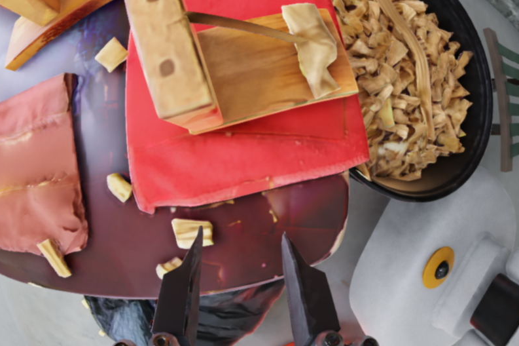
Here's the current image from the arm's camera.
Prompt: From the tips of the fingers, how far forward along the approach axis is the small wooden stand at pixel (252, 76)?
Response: 46 millimetres

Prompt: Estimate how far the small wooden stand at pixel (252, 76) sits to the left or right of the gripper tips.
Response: 6 millimetres right

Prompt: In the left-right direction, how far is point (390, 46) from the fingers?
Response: 177 millimetres right

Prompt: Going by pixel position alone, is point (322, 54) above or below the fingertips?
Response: above

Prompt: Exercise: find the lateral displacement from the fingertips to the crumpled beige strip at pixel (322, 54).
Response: 42 millimetres right

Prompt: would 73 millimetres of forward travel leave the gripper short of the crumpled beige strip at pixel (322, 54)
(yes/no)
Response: no

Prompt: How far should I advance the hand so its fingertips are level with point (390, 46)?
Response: 167 millimetres

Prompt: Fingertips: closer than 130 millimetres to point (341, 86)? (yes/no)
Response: yes

